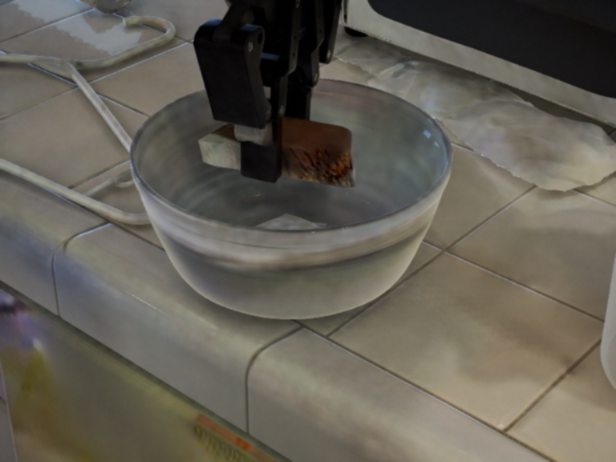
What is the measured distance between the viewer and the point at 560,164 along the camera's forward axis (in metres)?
0.753

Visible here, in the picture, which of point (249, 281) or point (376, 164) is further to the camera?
point (376, 164)

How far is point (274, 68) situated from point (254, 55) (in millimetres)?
37

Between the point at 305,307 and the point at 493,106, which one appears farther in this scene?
the point at 493,106

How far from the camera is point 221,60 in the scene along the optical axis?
1.792 feet

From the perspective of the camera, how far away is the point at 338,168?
61.9cm

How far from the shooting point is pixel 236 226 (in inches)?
22.02

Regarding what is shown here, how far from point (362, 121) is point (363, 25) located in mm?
232

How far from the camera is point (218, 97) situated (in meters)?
0.569

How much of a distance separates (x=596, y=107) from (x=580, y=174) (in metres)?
0.059

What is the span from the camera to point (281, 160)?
621 mm

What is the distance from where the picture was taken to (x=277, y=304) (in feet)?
1.957

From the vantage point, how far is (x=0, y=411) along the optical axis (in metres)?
0.882

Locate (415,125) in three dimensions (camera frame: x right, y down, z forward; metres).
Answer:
(0.062, -0.060, 0.667)

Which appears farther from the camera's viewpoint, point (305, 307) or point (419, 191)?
point (419, 191)

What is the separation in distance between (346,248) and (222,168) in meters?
0.156

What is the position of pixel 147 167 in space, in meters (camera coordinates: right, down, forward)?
(-0.088, -0.035, 0.642)
